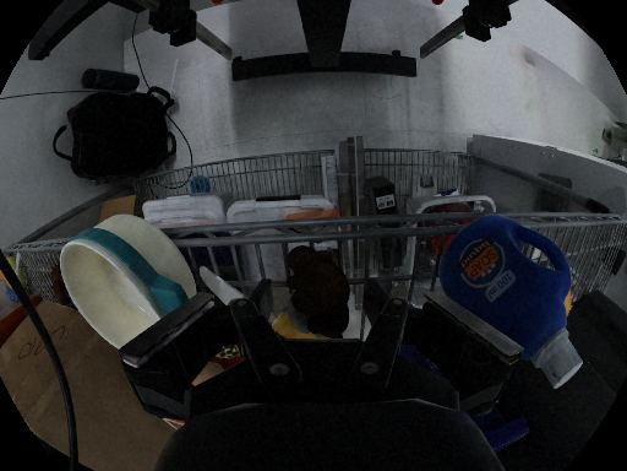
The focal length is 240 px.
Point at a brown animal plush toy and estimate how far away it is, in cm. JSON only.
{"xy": [314, 314], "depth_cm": 13.0}
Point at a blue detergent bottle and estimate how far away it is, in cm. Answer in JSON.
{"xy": [481, 259], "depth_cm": 11.7}
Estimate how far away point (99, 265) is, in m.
0.168
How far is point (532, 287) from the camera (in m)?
0.081
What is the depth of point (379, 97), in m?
0.730
